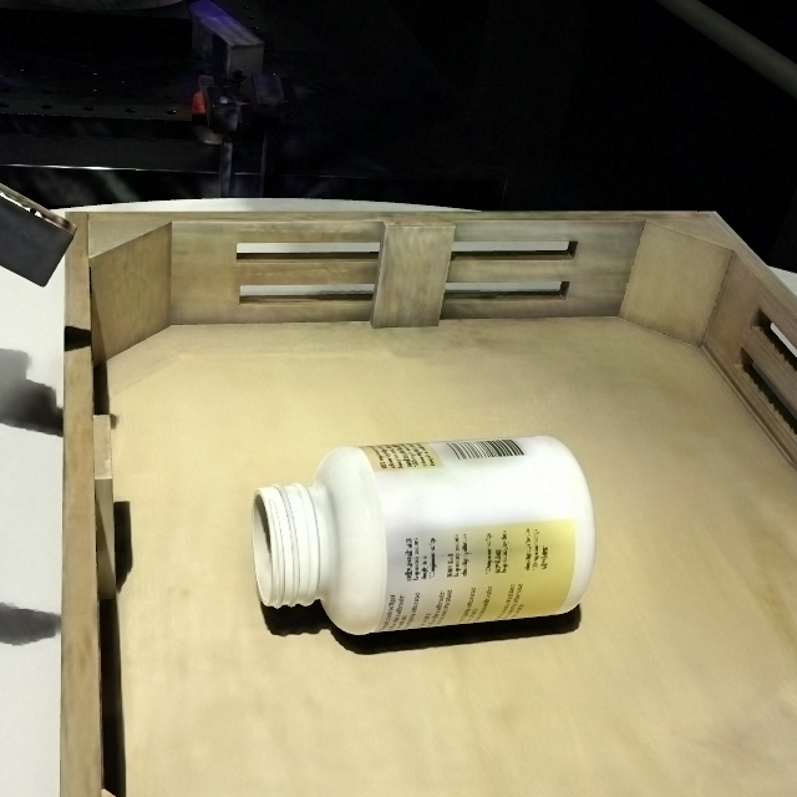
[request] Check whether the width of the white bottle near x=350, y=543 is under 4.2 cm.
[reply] No.
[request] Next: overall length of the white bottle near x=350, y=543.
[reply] I'd put the white bottle near x=350, y=543 at 10.4 cm.
